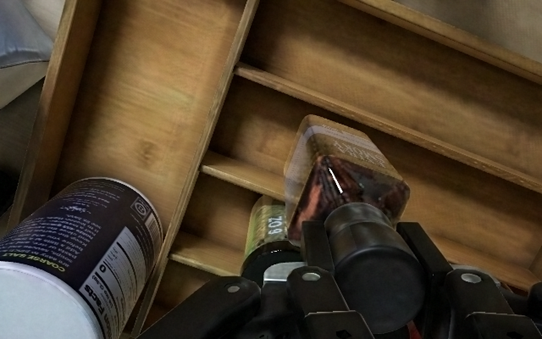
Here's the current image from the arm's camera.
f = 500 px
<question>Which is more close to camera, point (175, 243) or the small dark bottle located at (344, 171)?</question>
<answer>small dark bottle located at (344, 171)</answer>
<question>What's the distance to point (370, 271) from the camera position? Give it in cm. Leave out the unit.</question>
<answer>13.5</answer>
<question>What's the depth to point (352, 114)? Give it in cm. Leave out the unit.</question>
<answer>30.2</answer>
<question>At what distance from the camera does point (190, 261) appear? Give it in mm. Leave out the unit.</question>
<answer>329</answer>
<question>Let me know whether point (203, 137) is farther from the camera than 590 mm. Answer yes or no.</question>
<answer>No.</answer>
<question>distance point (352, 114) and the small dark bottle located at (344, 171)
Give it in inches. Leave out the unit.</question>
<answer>5.0</answer>
